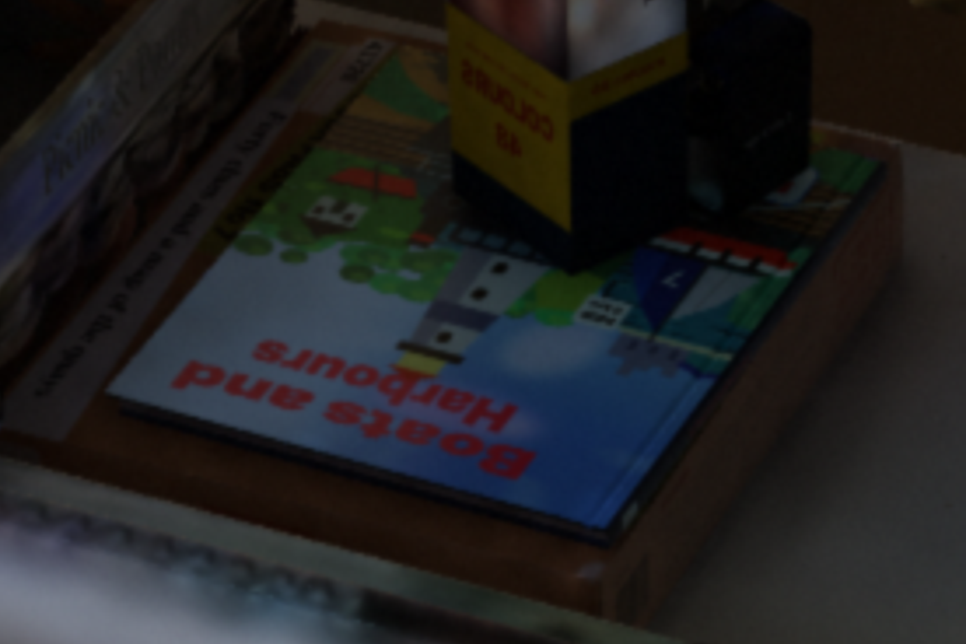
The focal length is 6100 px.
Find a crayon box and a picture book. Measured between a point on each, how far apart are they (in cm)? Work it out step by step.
Crayon box: at (614, 169), depth ≈ 227.0 cm
Picture book: at (365, 288), depth ≈ 228.9 cm
Gap in the image plane ≈ 10.1 cm
Depth gap = 228.9 − 227.0 = 1.9 cm
Straight-line distance = √(gap in the image plane² + depth gap²) = √(10.1² + 1.9²) = 10.3 cm
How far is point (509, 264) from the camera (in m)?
2.29
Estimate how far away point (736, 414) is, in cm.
224.6
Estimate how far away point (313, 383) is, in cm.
224.3
